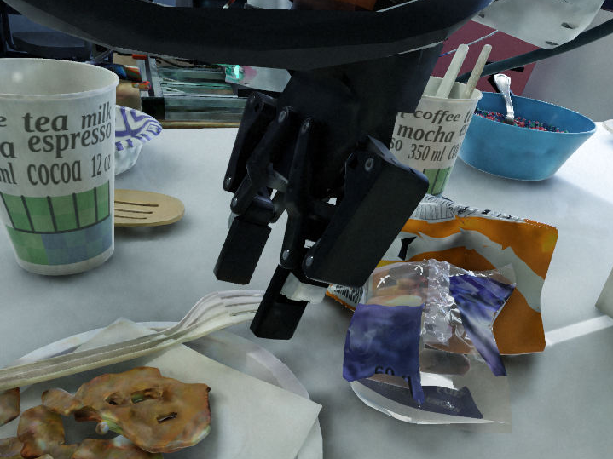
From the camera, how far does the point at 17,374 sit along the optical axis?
0.730ft

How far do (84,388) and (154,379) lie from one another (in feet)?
0.093

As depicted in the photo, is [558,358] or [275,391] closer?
[275,391]

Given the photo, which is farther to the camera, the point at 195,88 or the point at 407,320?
the point at 195,88

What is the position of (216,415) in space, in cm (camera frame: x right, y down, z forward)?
(-3.9, 8.3, 22.0)

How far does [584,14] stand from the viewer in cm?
18.4

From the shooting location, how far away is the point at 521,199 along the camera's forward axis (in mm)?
511

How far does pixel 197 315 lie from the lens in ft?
0.843

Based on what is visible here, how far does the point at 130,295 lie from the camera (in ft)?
1.017

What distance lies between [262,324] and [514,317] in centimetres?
14.7

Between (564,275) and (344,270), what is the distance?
25.7 cm

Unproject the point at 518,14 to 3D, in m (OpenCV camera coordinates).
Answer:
(0.091, -0.092, 0.211)

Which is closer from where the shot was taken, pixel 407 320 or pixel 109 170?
pixel 407 320

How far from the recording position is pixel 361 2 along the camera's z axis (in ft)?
0.647

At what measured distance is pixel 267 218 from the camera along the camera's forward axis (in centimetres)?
28.4

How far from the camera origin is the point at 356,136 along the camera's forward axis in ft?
0.678

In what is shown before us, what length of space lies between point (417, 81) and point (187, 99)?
750mm
